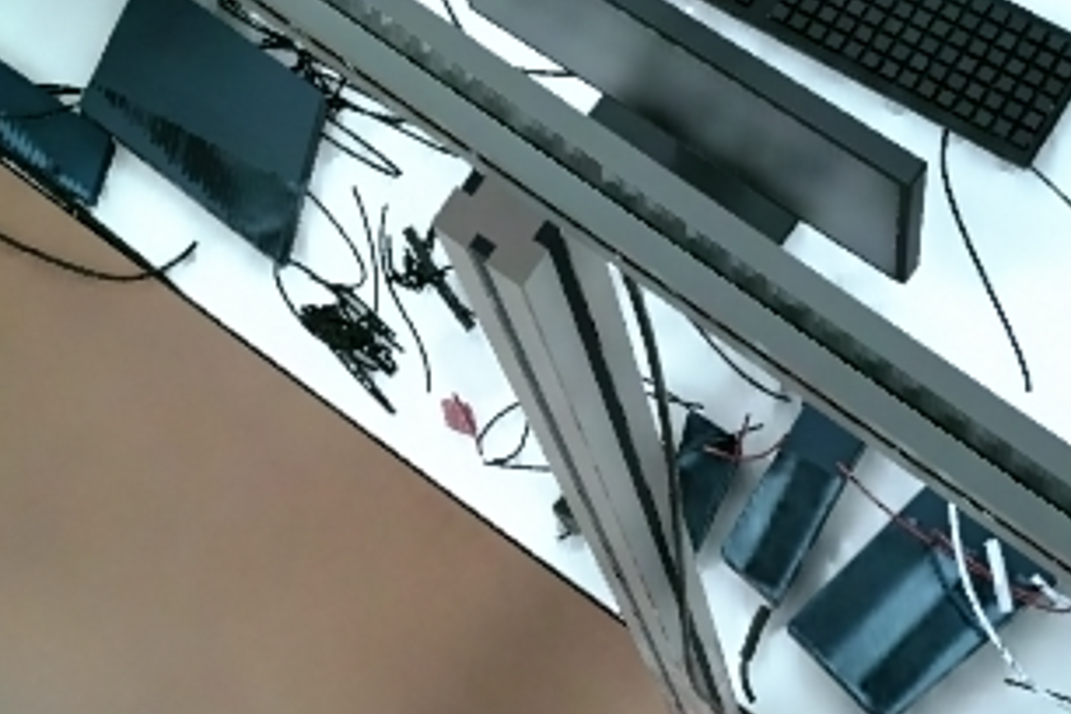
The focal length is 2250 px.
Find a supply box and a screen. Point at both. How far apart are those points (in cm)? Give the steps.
Supply box: pixel (897, 635), depth ≈ 183.1 cm
Screen: pixel (733, 134), depth ≈ 183.2 cm
Offset in the image plane ≈ 42.8 cm
Depth offset = 183.2 - 183.1 = 0.1 cm
Straight-line distance = √(offset in the image plane² + depth offset²) = √(42.8² + 0.1²) = 42.8 cm
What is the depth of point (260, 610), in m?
1.938
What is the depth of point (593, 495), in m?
1.034
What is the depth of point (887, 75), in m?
2.016
